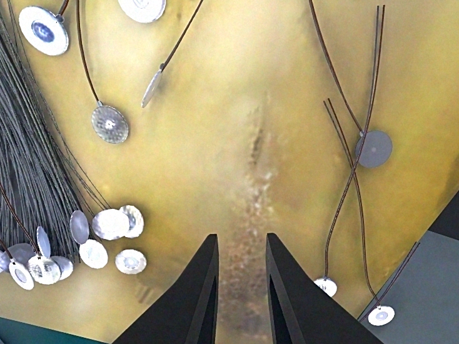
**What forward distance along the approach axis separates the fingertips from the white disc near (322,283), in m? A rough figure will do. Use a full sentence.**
For the fingertips to be even with the white disc near (322,283), the arm must advance 0.02 metres.

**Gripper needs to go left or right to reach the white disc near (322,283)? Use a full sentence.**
The white disc near (322,283) is positioned to the gripper's right.

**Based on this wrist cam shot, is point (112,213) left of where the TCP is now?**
Yes.

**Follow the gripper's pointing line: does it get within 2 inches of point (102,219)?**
No.

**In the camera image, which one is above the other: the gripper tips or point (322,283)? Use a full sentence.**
In the camera image, the gripper tips are above point (322,283).

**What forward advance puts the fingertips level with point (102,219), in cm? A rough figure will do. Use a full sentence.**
Measured along the approach axis, the fingertips are short of point (102,219) by 2 centimetres.

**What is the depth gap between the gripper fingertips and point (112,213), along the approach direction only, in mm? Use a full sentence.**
The forward distance from the fingertips along the gripper's pointing direction to point (112,213) is 25 millimetres.

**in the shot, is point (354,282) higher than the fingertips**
No.

